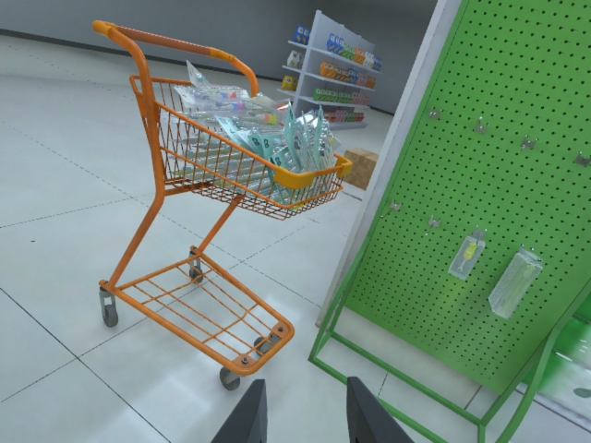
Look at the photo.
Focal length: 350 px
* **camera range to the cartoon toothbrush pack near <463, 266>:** 39.7in
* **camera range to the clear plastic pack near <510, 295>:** 34.8in
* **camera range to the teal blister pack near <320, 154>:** 30.0in
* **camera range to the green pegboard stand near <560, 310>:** 38.3in
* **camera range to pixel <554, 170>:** 35.4in
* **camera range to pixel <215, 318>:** 51.5in
